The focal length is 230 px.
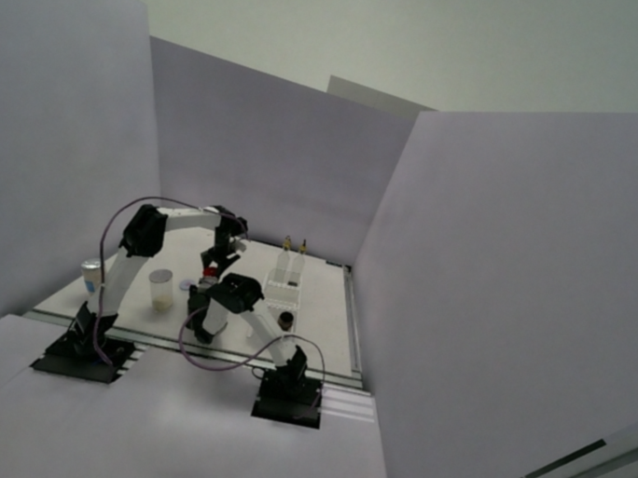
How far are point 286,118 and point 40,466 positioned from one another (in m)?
1.288

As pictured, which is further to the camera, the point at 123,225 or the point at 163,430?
the point at 123,225

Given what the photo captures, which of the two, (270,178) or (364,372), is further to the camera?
(270,178)

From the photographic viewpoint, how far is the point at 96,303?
620 millimetres

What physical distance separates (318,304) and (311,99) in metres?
0.975

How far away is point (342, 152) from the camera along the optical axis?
3.717 feet

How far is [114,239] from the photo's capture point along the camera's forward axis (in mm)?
1055

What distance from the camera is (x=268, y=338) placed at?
2.141 feet

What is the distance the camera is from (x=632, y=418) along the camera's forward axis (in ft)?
0.887

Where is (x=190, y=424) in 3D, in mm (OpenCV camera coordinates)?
(-341, 490, 624)

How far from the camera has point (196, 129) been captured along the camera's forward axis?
1118 mm

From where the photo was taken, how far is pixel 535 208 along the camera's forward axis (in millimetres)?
430

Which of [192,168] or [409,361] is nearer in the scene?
[409,361]

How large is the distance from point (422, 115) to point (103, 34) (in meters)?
1.249

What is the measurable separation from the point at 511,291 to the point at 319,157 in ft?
3.160

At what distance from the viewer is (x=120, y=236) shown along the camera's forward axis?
3.566ft

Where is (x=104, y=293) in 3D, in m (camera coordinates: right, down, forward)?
(-0.578, 0.144, 0.620)

